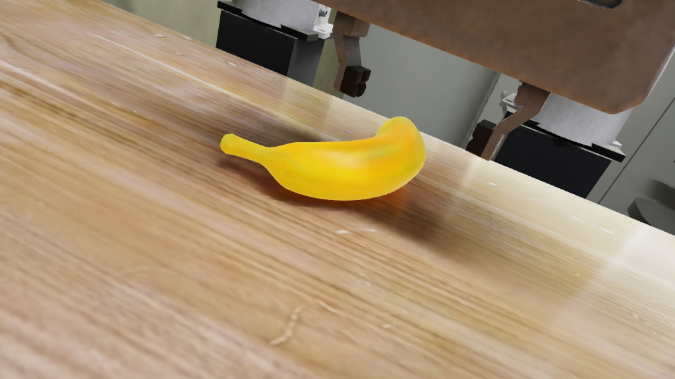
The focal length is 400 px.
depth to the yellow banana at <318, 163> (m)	0.205
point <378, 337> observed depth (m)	0.150
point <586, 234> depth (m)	0.295
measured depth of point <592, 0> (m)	0.173
